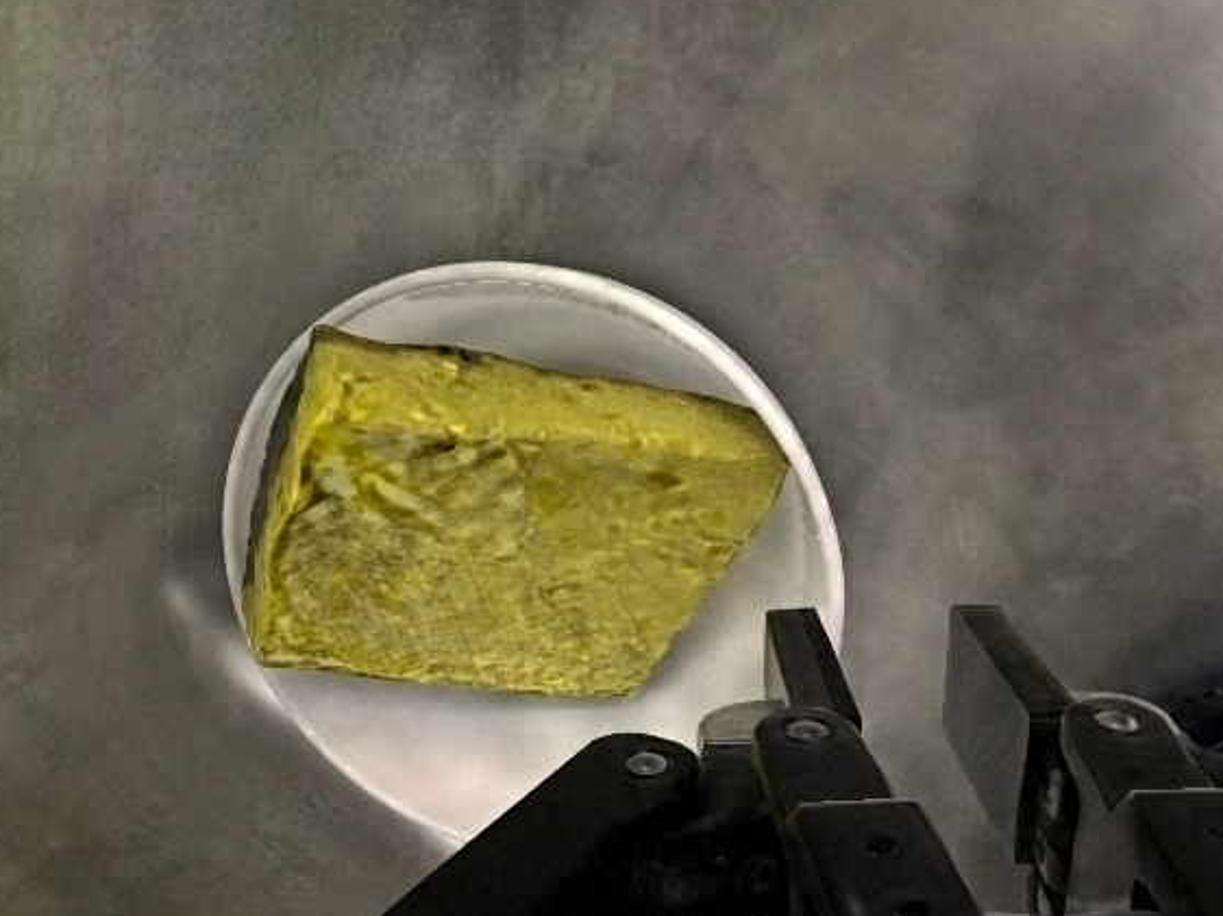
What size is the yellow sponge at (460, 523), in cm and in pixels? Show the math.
Actual size ≈ 8.6 cm
Edges: (256, 489), (728, 568)
Size in pixels = sqrt((728 - 256)^2 + (568 - 489)^2) = 479 px
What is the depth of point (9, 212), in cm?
15.4
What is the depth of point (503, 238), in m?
0.232
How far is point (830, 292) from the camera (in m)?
0.222
